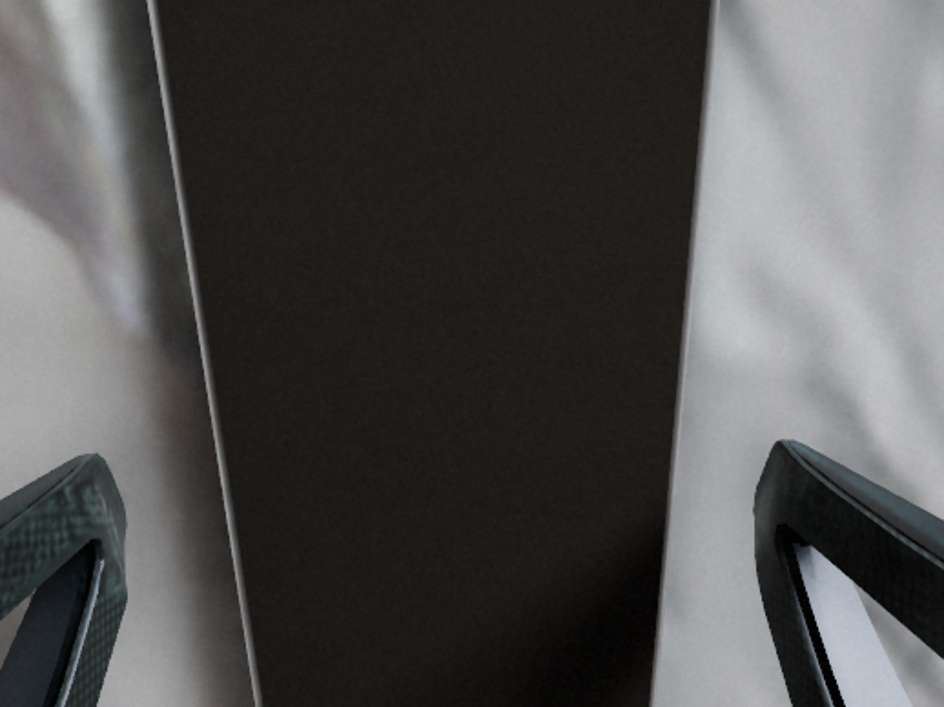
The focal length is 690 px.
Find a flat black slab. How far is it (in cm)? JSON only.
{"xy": [500, 465], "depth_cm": 10.7}
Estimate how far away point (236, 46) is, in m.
0.088
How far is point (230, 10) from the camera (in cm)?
8.7
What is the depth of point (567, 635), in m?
0.117
